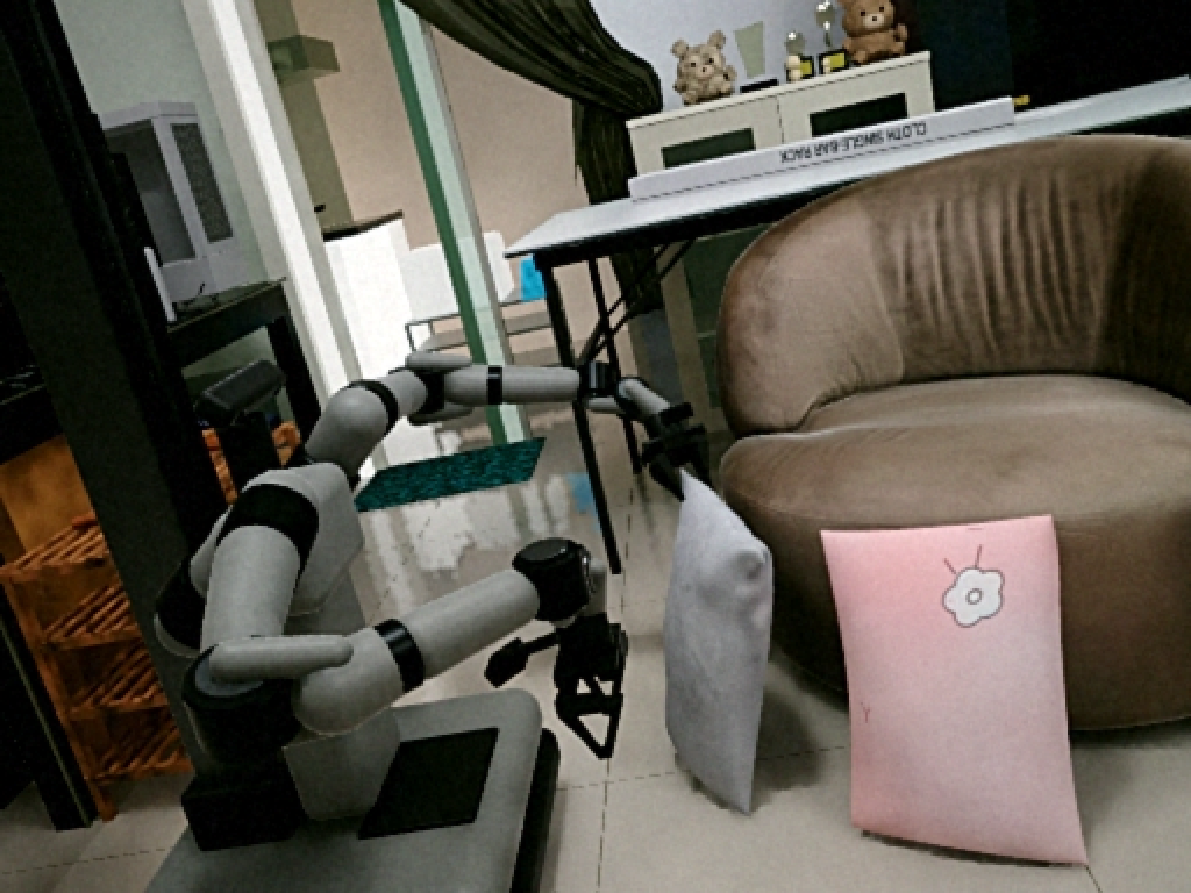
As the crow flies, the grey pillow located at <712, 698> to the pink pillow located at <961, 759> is 1.1ft.
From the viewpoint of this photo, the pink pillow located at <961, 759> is 4.0ft away.
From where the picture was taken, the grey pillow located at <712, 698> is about 4.6ft away.
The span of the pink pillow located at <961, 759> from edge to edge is 0.8ft.
